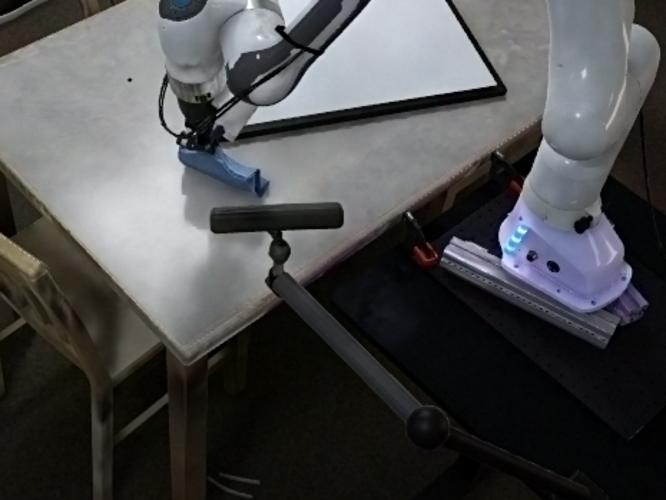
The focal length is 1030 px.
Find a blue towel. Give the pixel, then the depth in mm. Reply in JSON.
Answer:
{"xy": [247, 176], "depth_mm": 1697}

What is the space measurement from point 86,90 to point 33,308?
427 millimetres

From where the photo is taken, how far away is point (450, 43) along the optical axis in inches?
82.59

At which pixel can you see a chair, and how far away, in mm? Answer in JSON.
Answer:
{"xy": [115, 347], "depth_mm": 1925}

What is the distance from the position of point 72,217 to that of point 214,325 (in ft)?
1.078

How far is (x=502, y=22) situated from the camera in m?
2.180

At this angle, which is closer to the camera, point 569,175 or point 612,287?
point 569,175

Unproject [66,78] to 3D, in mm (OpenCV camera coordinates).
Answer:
(-507, -327, 1939)

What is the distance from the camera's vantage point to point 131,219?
1734 mm

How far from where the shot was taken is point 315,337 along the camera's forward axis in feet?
8.337

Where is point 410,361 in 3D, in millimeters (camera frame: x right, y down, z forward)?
(123, 178, 1642)

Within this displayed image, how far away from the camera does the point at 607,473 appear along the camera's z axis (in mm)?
1553

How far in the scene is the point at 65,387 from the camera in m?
2.374

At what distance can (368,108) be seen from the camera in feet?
6.390

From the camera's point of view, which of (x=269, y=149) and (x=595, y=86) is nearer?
(x=595, y=86)

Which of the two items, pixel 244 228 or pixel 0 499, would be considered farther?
pixel 0 499

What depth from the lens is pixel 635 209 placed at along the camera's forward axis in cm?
190.8

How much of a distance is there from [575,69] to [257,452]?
4.158 ft

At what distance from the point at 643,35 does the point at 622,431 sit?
591 mm
